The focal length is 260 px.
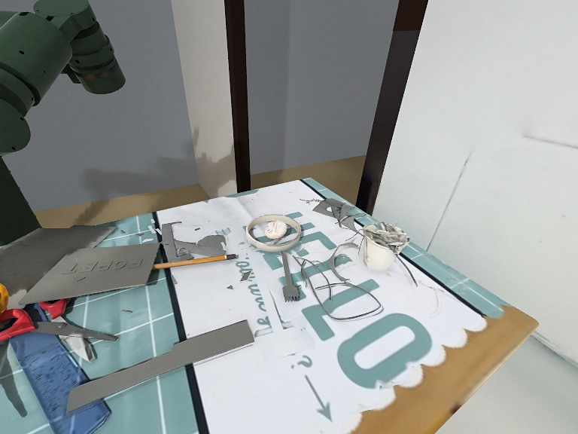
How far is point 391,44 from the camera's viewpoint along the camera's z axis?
0.527m

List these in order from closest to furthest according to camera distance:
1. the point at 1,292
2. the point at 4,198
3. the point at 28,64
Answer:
the point at 1,292
the point at 28,64
the point at 4,198

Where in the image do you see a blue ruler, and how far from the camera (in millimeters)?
[53, 376], 229 millimeters

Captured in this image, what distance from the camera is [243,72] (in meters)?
1.169

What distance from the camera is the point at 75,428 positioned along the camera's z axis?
0.653 feet

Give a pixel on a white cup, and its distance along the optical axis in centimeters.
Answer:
[375,252], 33.8 centimeters

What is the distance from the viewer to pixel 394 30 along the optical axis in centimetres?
51.5

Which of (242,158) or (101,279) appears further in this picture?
(242,158)

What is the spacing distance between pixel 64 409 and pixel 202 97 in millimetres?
1756

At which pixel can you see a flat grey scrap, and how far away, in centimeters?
(190, 249), 38.1 centimeters

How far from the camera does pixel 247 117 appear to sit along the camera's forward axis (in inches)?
50.36

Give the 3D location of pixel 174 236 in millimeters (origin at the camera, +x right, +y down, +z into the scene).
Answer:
(-182, 30, 407)

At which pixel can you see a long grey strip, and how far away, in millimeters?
(216, 346), 258 millimeters

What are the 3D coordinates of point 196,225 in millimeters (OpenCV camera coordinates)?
(-156, 15, 433)

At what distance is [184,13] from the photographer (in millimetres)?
1544

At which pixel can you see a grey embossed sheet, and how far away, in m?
[97, 272], 0.322 m

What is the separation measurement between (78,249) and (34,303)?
0.091 metres

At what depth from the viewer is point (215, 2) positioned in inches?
45.26

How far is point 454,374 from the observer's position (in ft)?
0.816

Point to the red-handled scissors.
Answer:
[23, 321]

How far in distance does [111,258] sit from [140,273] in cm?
6.0

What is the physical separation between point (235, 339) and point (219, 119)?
57.36 inches
